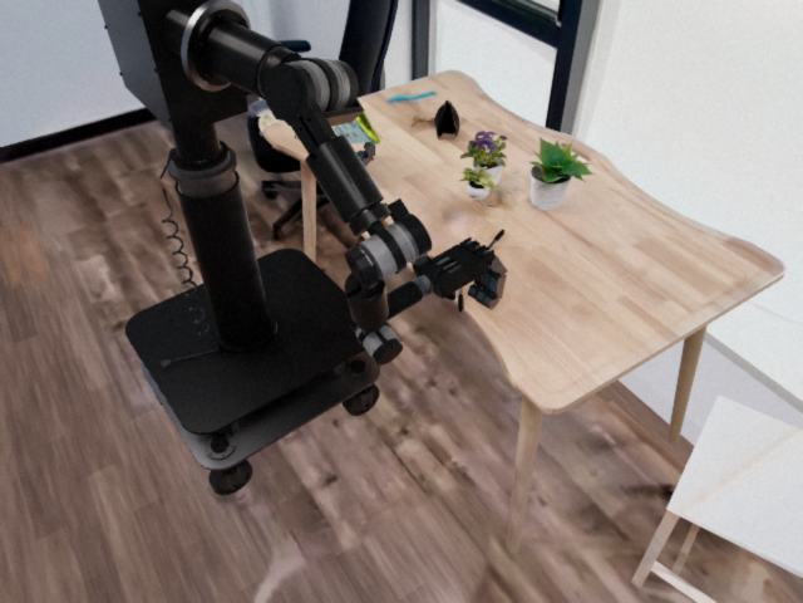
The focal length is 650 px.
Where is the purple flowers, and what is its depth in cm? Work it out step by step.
Position in the image: (489, 153)
Opposite edges: (469, 142), (505, 163)
Apparent size = √((505 − 469)² + (163 − 142)²) = 42 px
Actual size ≈ 11.9 cm
Distance from the camera = focal length × actual size / apparent size = 650 × 11.9 / 42 = 184.2 cm
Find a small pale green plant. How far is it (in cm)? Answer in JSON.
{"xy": [479, 185], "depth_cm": 184.2}
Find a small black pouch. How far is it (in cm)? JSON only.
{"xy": [449, 116], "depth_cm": 206.1}
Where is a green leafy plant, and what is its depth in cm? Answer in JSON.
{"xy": [558, 161], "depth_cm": 177.6}
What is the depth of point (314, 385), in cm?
205.9
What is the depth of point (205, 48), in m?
1.18
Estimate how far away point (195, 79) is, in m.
1.21
